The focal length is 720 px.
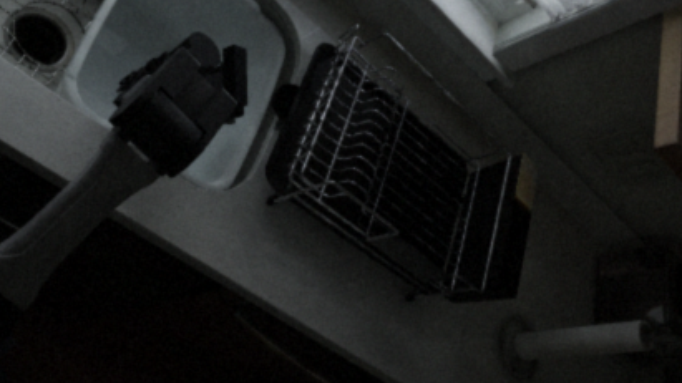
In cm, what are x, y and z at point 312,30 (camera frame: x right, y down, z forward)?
(-5.2, -30.3, 135.2)

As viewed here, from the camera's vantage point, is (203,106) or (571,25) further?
(571,25)

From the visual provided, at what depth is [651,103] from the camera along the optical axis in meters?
1.418

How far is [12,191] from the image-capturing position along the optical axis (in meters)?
1.124

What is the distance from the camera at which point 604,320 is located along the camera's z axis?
5.765 feet

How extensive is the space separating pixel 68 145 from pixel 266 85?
0.409 metres

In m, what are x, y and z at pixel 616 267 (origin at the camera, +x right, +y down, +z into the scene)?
(0.699, 0.193, 1.800)

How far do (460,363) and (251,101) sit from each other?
65.1 centimetres

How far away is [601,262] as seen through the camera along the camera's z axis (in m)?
1.840

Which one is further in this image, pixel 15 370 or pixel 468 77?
pixel 15 370

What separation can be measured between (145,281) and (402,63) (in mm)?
671

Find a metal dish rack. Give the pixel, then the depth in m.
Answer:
(409, 254), 1.198 m

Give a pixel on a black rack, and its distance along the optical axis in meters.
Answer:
(506, 266), 1.325 meters

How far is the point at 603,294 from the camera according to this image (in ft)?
5.887

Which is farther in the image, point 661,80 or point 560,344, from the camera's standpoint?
point 560,344

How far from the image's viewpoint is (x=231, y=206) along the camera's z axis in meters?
1.149

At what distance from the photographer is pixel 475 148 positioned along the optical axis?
5.287ft

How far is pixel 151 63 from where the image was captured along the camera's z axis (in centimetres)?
107.7

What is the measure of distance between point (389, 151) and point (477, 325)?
0.422m
